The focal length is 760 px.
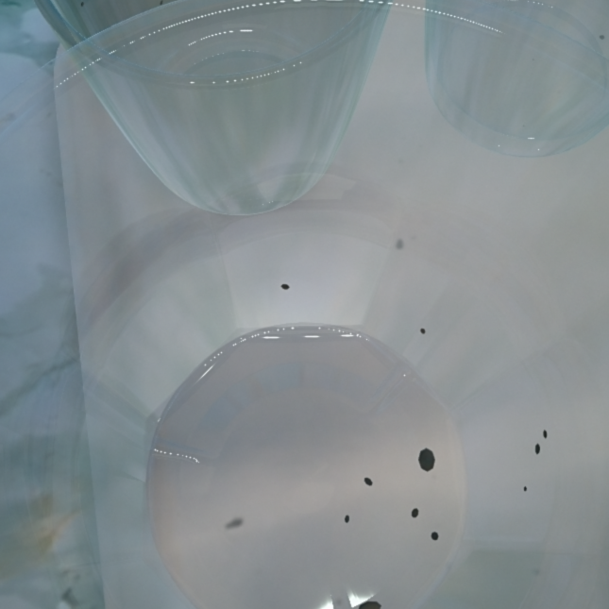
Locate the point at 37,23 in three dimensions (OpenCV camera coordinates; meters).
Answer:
(-0.082, -0.087, 0.228)

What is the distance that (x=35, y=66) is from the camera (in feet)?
0.734

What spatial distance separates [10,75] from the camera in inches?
8.78

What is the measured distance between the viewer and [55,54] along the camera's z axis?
0.225 meters

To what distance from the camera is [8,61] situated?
0.736 ft

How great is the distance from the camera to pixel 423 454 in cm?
13.9

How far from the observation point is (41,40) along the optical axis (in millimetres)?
227

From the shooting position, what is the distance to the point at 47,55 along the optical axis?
0.738 ft

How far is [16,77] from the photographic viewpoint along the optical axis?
0.223 m

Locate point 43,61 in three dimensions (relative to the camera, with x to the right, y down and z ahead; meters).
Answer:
(-0.079, -0.073, 0.224)

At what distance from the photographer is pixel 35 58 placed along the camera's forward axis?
0.225 metres

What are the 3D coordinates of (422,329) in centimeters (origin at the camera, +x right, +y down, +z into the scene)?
(2.0, 0.4, 13.0)
